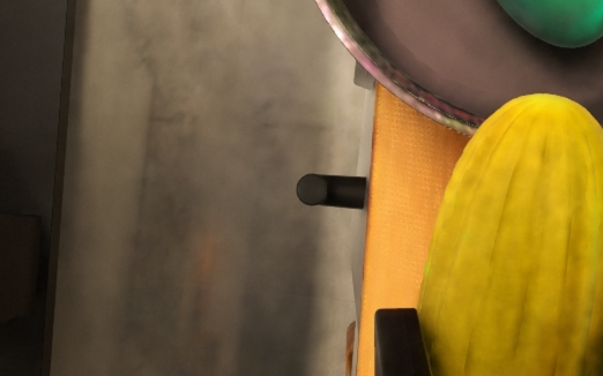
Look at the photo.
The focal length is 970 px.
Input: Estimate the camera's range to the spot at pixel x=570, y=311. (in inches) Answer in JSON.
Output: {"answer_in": 5.8}
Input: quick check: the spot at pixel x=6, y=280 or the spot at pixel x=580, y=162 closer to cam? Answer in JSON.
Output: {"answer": "spot at pixel x=580, y=162"}
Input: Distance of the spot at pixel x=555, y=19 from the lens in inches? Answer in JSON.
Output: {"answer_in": 9.5}
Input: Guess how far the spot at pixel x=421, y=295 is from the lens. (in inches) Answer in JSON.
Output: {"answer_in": 6.5}
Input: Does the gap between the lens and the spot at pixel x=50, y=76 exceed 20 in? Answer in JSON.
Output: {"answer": true}
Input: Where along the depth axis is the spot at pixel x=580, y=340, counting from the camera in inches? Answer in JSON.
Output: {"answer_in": 5.8}
